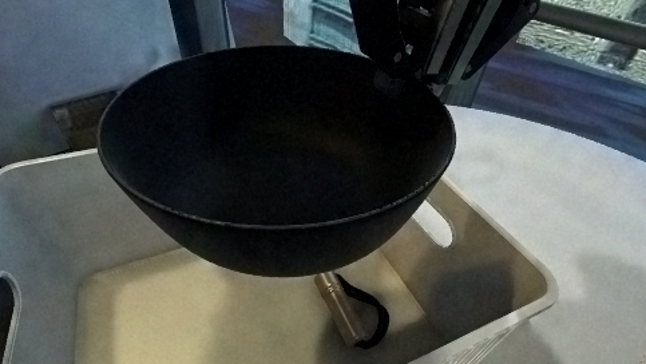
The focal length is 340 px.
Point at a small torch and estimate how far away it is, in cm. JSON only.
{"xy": [352, 331], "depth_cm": 35.1}
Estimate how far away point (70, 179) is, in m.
0.334
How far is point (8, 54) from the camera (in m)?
1.439
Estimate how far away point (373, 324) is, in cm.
38.3
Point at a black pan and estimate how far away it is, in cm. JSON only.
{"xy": [220, 139], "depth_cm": 24.8}
